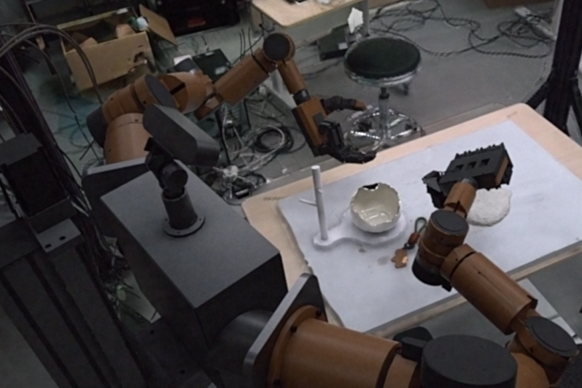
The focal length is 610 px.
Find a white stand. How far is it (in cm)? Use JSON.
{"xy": [343, 233], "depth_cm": 160.7}
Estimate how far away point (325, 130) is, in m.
1.658
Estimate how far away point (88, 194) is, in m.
1.207
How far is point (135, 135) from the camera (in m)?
1.297
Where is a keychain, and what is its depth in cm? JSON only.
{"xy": [401, 257], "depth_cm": 153.7}
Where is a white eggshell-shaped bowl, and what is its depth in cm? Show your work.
Position in the image: (368, 215)
Endpoints: (349, 214), (401, 202)
Apparent size = sqrt((401 - 349)^2 + (214 - 202)^2) = 53 px
True size ≈ 13.7 cm
Depth = focal length * true size / apparent size = 610 * 13.7 / 53 = 157.7 cm
